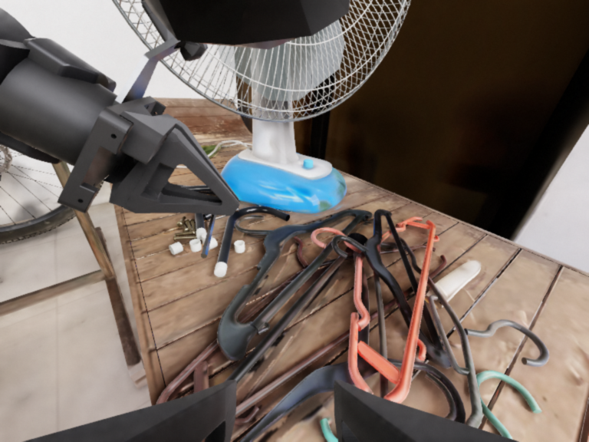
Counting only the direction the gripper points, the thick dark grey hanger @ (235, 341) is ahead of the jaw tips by 0.111 m.
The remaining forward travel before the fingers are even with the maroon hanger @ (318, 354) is 0.121 m.
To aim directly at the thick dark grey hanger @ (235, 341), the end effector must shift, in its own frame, down.
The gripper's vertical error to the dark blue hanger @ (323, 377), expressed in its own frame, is 0.046 m down.
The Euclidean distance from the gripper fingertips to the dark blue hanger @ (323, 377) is 0.113 m.
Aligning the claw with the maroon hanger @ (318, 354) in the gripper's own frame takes 0.025 m to the right and 0.037 m down.
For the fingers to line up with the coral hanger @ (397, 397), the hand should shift 0.075 m to the right.
